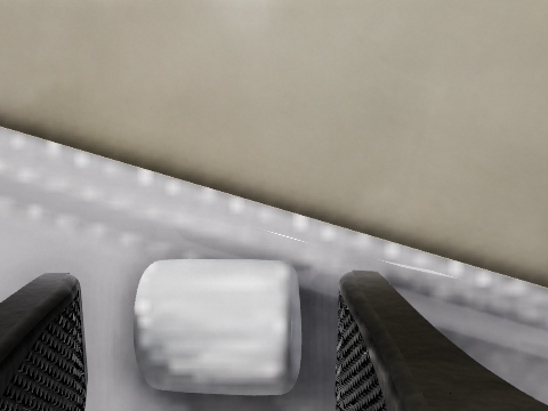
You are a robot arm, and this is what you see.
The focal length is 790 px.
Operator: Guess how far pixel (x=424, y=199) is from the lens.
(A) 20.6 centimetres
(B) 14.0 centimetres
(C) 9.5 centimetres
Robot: B
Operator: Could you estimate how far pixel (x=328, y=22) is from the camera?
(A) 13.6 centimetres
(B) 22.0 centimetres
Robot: A
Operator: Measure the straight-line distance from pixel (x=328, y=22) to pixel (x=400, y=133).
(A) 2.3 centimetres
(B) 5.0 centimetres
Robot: A
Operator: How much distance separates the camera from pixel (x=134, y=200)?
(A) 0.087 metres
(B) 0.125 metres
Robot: B
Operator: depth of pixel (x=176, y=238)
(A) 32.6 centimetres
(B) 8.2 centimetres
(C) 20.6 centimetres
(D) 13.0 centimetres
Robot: D
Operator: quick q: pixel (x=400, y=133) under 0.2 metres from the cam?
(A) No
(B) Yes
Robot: B
